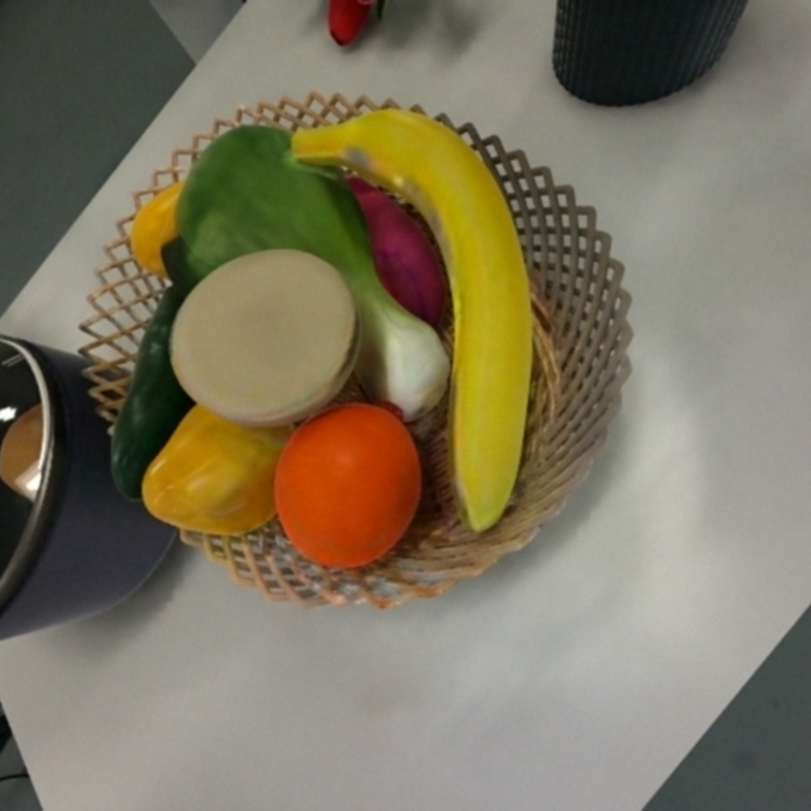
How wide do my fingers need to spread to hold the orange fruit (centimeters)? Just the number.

6.2

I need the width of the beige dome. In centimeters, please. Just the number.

7.9

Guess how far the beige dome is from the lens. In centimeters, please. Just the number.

15.8

